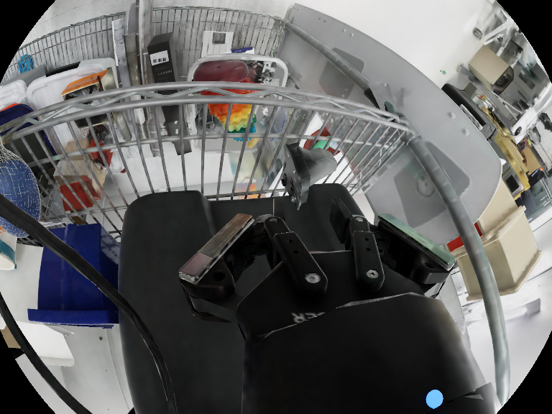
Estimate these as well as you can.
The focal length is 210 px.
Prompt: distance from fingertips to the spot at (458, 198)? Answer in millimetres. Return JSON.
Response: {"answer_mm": 219}

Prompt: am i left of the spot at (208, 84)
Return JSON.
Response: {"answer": false}

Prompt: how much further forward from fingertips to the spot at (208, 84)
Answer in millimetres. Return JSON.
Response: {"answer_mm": 16}

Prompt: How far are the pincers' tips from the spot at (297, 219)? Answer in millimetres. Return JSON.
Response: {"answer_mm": 102}

